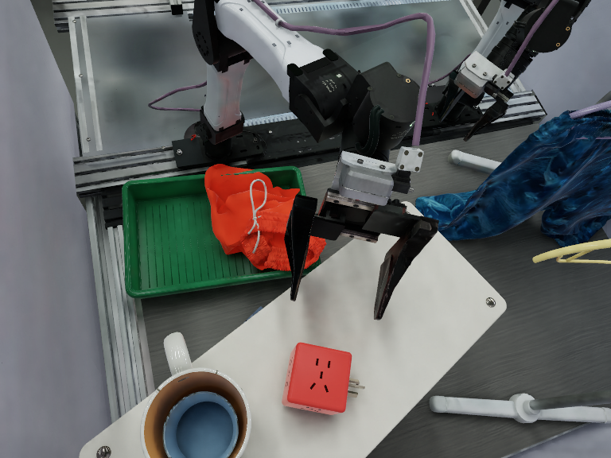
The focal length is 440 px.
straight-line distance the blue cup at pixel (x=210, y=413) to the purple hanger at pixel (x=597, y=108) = 692 mm
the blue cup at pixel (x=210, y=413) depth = 459 mm
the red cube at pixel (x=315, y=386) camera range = 441 mm
